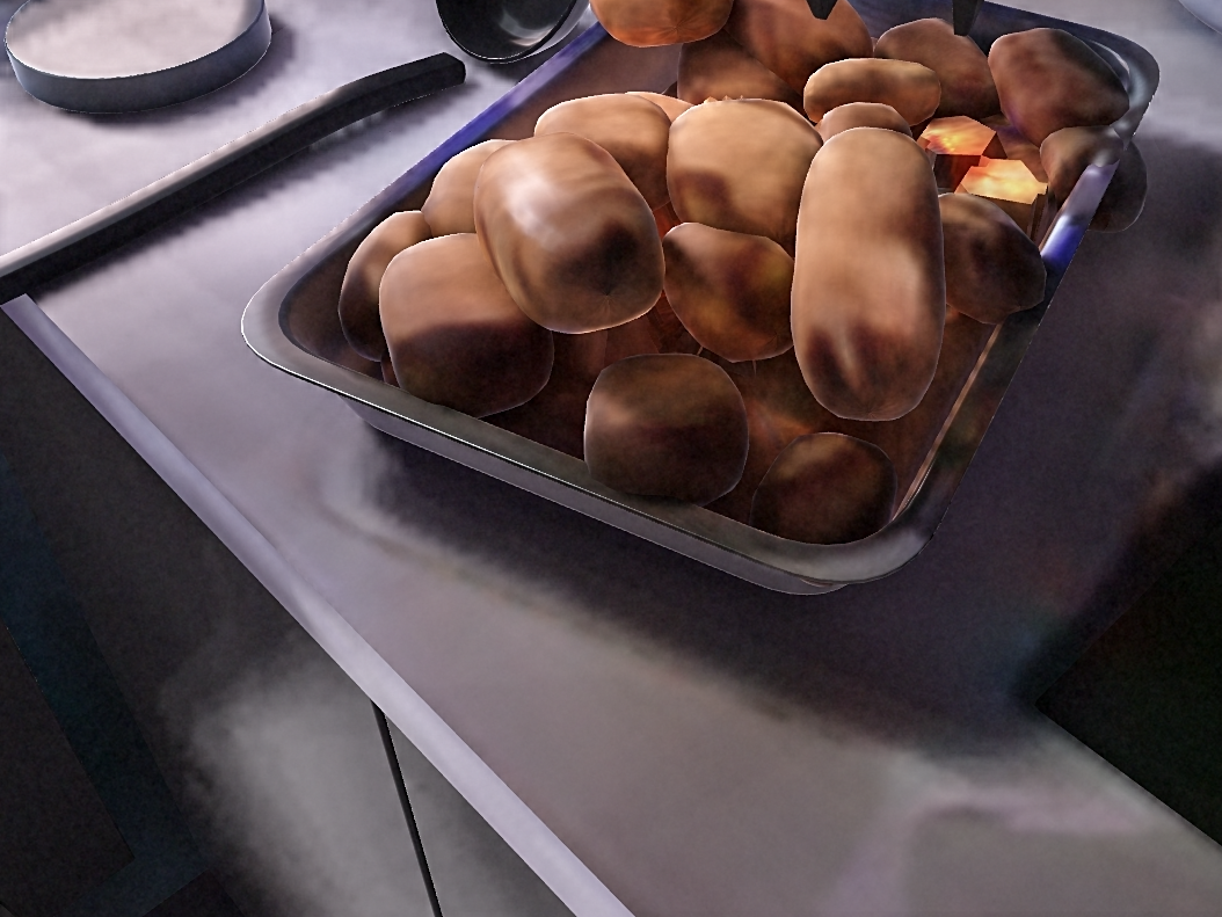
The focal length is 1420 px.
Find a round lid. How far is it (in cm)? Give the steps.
Pixel: (162, 20)
Opposite edges: (12, 67), (265, 4)
Size in pixels = √((265 − 12)² + (67 − 4)²) = 261 px
Physical size ≈ 8.9 cm
Distance = focal length × physical size / size in pixels = 1420 × 8.9 / 261 = 48.4 cm
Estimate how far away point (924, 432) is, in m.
0.350
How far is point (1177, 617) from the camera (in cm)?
33.1
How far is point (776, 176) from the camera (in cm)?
35.9
